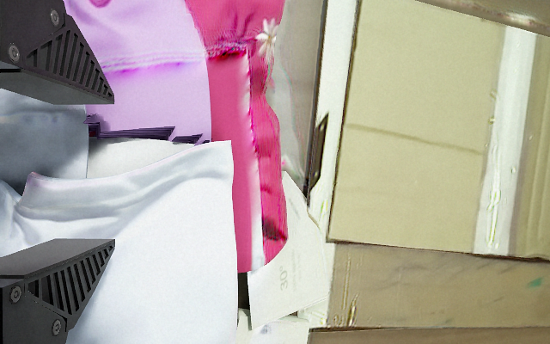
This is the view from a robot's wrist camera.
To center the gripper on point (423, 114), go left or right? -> right
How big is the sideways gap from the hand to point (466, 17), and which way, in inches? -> right: 9.0 in
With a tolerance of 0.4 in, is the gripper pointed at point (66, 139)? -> no
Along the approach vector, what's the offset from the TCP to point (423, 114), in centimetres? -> 14.8 cm
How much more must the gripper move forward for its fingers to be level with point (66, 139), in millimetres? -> 13 mm
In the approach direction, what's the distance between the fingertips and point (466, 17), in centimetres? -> 15.6 cm
